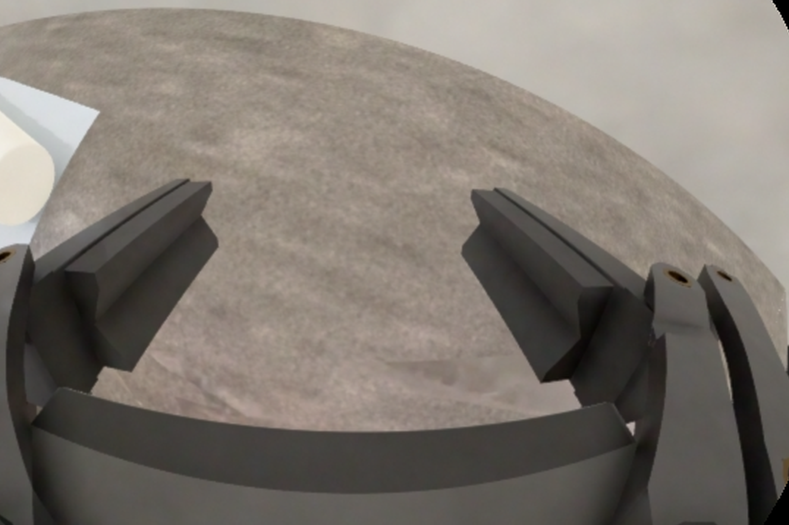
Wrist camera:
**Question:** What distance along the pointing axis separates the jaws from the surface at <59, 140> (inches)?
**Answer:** Roughly 8.5 in

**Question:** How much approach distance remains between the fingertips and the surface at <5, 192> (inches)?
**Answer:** Roughly 4.5 in

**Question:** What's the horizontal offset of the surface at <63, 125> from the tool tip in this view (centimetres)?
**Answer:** 33.7 cm left

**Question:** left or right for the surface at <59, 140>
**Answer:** Left

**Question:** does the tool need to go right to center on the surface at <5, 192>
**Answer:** No

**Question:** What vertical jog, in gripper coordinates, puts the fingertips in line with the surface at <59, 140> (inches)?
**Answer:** 1.1 in up

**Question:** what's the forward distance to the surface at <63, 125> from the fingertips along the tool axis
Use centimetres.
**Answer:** Roughly 22.9 cm

